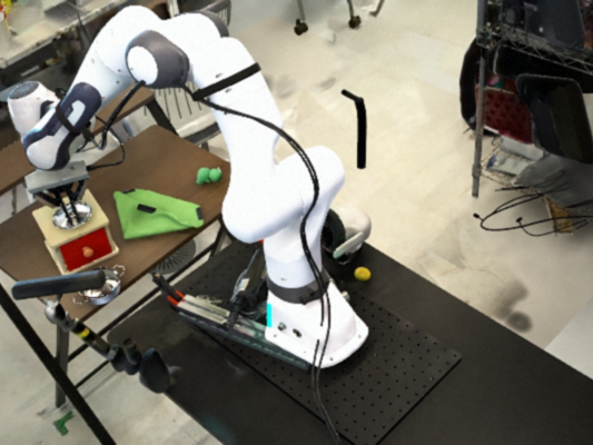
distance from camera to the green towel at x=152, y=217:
2.14 m
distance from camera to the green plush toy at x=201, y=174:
2.23 m
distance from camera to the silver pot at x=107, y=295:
1.93 m
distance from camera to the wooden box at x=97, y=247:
2.03 m
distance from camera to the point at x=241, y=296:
1.81 m
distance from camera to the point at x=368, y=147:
3.42 m
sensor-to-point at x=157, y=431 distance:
2.52 m
